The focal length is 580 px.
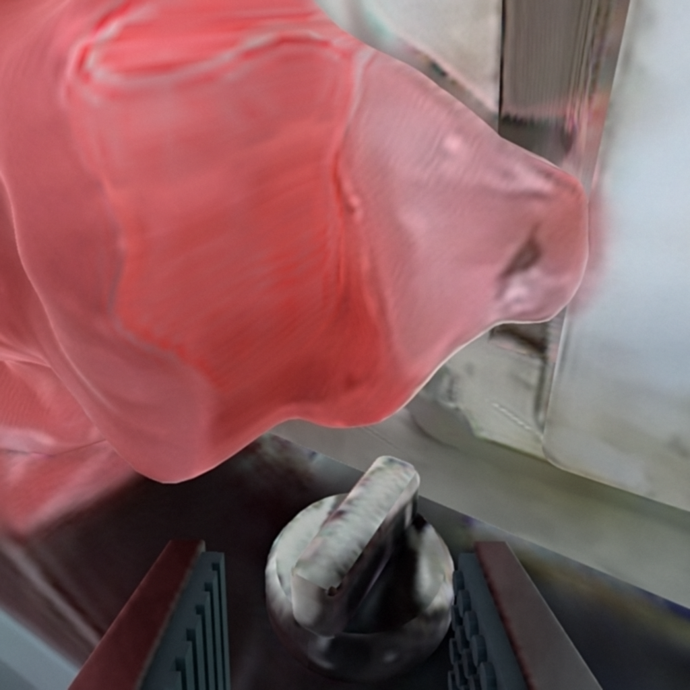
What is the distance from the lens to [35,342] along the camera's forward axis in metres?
0.115

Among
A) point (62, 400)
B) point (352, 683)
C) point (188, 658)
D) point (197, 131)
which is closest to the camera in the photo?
point (188, 658)

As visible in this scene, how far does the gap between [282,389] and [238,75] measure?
0.199 feet

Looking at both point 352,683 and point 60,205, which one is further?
point 352,683

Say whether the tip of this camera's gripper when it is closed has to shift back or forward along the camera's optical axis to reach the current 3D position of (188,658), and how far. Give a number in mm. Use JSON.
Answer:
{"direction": "back", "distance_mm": 19}

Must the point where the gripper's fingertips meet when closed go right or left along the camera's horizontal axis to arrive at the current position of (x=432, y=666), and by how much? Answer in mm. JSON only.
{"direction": "right", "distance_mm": 19}

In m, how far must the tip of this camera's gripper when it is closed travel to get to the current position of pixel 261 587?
0.059

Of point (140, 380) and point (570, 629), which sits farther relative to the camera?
point (570, 629)

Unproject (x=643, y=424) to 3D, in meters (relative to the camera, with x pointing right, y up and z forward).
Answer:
(0.076, -0.020, 0.149)

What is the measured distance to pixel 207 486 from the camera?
16.0cm

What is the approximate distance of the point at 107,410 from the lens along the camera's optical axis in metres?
0.106

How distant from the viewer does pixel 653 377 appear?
14.2cm

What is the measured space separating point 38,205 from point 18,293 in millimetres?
41

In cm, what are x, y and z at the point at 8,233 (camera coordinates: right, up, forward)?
(-6.1, 2.0, 10.6)

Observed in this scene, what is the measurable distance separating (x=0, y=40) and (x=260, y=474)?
4.61 inches

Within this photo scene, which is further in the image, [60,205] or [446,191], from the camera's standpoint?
[446,191]

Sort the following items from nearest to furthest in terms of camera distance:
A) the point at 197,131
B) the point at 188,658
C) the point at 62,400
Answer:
the point at 188,658 → the point at 197,131 → the point at 62,400

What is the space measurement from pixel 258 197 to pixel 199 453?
0.160ft

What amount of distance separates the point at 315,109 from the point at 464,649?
0.097 metres

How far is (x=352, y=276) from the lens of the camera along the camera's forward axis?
0.129 metres

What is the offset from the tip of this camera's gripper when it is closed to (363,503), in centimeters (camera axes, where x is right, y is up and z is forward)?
(0.5, 0.6, 4.2)

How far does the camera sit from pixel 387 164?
0.122m

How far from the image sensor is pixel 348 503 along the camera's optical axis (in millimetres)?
123

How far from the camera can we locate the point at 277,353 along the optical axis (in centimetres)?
11.9

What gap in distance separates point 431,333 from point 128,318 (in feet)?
0.213

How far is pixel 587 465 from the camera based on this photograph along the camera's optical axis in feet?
0.533

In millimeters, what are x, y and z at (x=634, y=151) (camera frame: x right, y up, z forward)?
(61, 40, 122)
